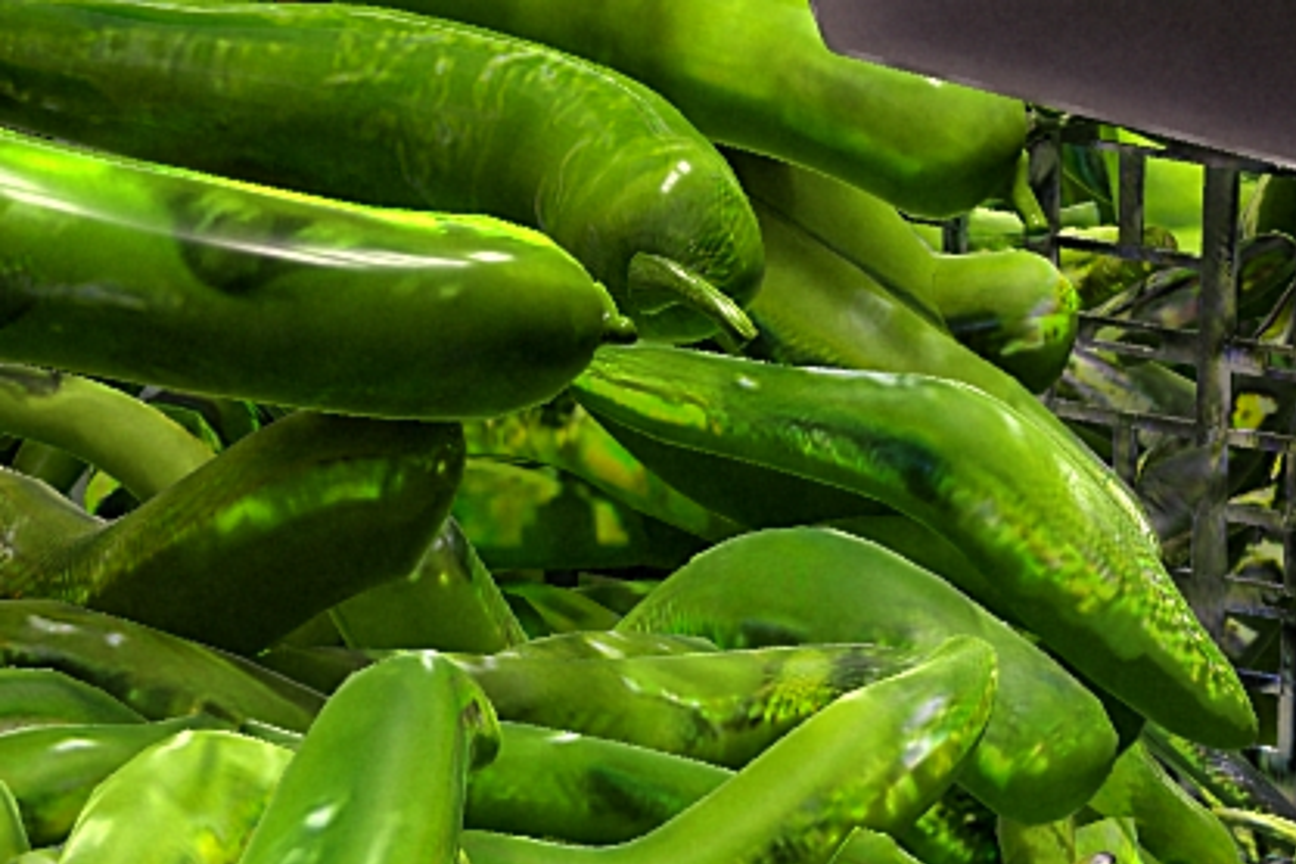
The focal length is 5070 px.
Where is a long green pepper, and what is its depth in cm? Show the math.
Location: (495, 306)
Edge pixels: (287, 406), (324, 199)
Size in pixels = sqrt((324 - 287)^2 + (406 - 199)^2) = 210 px
Physical size ≈ 3.8 cm
Distance = focal length * physical size / size in pixels = 5070 * 3.8 / 210 = 91.7 cm
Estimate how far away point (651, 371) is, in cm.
108.3
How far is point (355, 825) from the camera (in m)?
0.843
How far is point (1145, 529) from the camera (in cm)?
109.8
